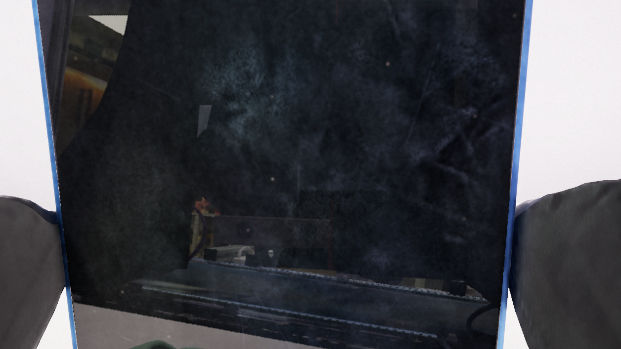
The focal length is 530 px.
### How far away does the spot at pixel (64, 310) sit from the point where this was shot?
about 0.256 m

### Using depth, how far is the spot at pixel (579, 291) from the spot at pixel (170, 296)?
about 0.059 m

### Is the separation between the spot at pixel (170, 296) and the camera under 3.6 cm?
no

